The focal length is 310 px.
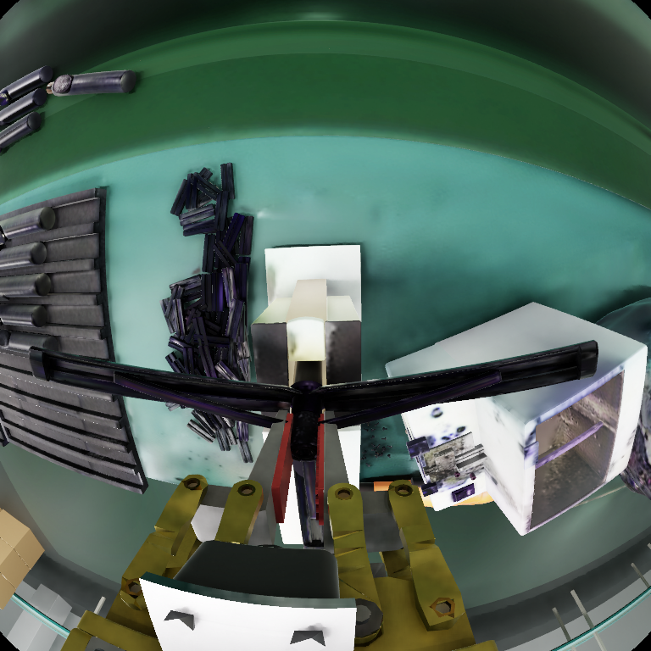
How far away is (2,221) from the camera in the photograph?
0.210 metres

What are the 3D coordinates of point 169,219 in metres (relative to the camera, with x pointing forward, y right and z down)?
(0.250, -0.144, -0.098)

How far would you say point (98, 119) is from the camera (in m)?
0.221

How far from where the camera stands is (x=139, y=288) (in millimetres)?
266

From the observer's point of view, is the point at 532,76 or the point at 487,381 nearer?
the point at 487,381

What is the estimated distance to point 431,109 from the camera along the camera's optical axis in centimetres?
22.6

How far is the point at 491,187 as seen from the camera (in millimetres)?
240

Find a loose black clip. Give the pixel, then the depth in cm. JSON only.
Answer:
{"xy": [208, 250], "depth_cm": 25.5}

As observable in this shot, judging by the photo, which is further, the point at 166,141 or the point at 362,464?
the point at 362,464

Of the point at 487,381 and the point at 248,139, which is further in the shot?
the point at 248,139

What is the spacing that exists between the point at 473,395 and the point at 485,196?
0.210 metres

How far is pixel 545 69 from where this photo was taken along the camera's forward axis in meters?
0.200

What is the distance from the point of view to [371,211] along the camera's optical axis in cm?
24.9

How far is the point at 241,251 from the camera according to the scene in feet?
0.830

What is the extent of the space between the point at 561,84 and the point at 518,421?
38.0cm

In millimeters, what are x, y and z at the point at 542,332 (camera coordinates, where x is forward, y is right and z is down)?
(205, 174, 6)

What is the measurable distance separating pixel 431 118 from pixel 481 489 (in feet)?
1.105

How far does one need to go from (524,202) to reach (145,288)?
382 millimetres
